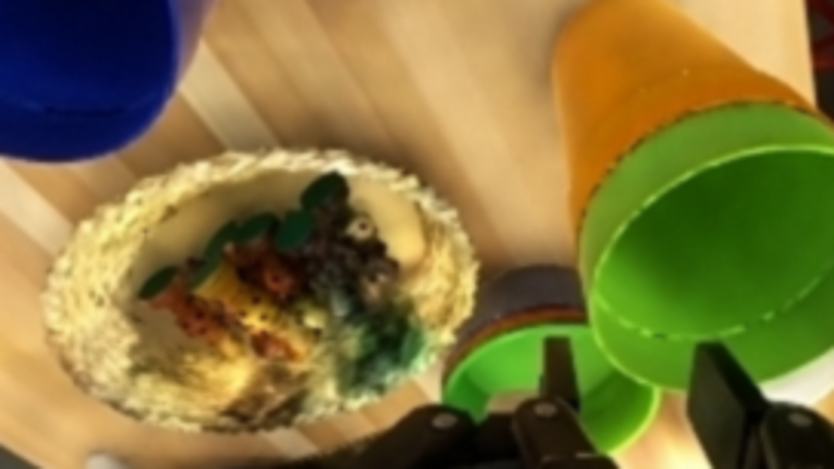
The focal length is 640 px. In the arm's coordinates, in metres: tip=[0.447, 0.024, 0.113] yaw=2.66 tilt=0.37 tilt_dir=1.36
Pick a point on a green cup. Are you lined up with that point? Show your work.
Green cup: pixel (789, 259)
Going straight down, the gripper lands at: (578, 192)
Error right in the image ≈ 0.070 m
Error up in the image ≈ -0.012 m
Image right, in the arm's axes = (cos(yaw), sin(yaw)) = (cos(2.66), sin(2.66)) = (-0.886, 0.463)
Image up, in the arm's axes = (-sin(yaw), cos(yaw)) = (-0.463, -0.886)
Move = error right · image right + error up · image up = 0.070 · (-0.886, 0.463) + (-0.012) · (-0.463, -0.886) = (-0.056, 0.043) m
Target = tip + move = (0.447, 0.024) + (-0.056, 0.043) = (0.391, 0.067) m
Length of the move = √((-0.056)² + 0.043²) = 0.071 m
Lined up (within 0.02 m)? 0.071 ≥ 0.02, so no
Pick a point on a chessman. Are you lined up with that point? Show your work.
Chessman: pixel (323, 188)
Going straight down, the gripper lands at: (578, 192)
Error right in the image ≈ -0.113 m
Error up in the image ≈ -0.052 m
Image right, in the arm's axes = (cos(yaw), sin(yaw)) = (cos(2.66), sin(2.66)) = (-0.886, 0.463)
Image up, in the arm's axes = (-sin(yaw), cos(yaw)) = (-0.463, -0.886)
Move = error right · image right + error up · image up = -0.113 · (-0.886, 0.463) + (-0.052) · (-0.463, -0.886) = (0.124, -0.006) m
Target = tip + move = (0.447, 0.024) + (0.124, -0.006) = (0.571, 0.018) m
Length of the move = √(0.124² + (-0.006)²) = 0.124 m
Lined up (within 0.02 m)? 0.124 ≥ 0.02, so no
